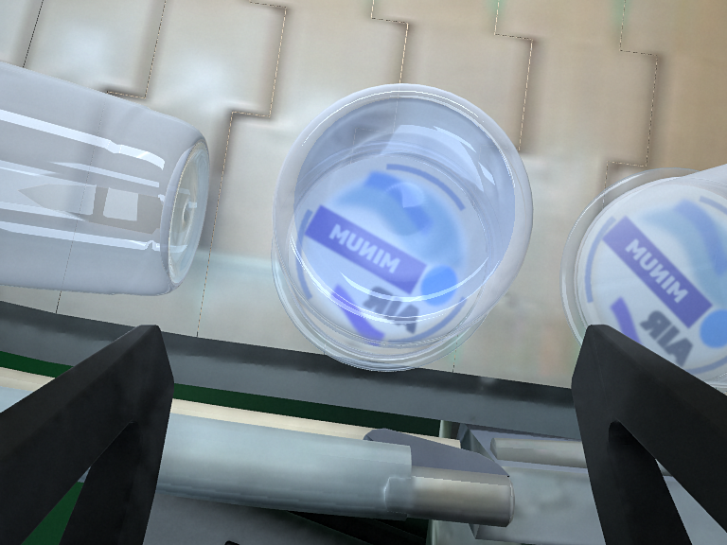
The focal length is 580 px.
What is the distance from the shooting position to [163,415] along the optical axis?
92 millimetres

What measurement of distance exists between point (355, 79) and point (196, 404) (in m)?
0.108

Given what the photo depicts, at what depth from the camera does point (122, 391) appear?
0.077 m

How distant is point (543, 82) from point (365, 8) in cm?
5.9

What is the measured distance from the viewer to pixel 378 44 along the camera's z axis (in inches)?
6.99

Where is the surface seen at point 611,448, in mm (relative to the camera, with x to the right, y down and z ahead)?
(35, 25, 83)

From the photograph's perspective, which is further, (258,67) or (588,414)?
(258,67)

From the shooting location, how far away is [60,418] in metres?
0.062

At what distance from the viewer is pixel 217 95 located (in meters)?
0.177

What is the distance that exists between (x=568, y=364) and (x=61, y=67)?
0.580 feet

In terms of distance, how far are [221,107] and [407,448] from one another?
0.377 ft

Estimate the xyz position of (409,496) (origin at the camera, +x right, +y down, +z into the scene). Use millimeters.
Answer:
(9, 45, 118)

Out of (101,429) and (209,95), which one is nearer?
(101,429)

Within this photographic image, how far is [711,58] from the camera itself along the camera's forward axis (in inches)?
6.97

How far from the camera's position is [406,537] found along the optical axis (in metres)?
0.822

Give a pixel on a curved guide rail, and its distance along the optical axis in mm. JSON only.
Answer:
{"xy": [346, 474], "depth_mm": 119}

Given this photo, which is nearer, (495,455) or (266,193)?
(495,455)

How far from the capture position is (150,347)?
87 mm
